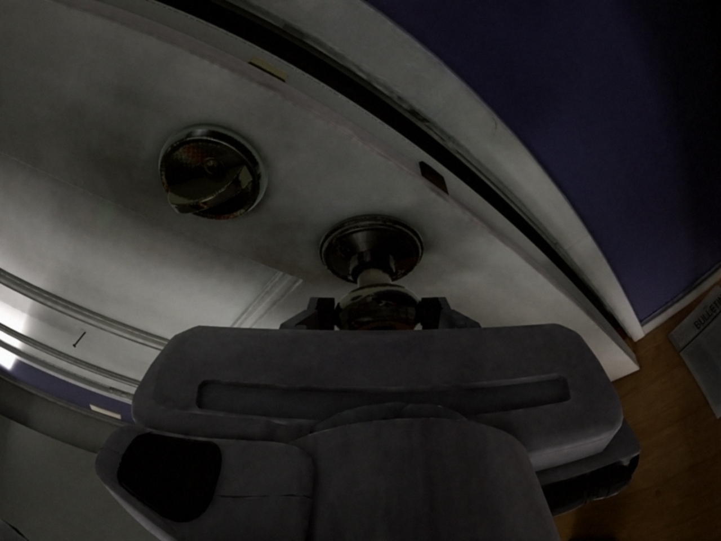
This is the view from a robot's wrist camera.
Prompt: Which is nearer to the camera, would you say: the spot at <423, 216> or the spot at <209, 101>?
Response: The spot at <209, 101>.

Prompt: Which is nearer to the camera, would you say: the spot at <477, 427> or the spot at <659, 360>?
Response: The spot at <477, 427>.

Prompt: Which is nearer to the camera, would you say: the spot at <568, 390> or the spot at <219, 289>?
Response: The spot at <568, 390>.

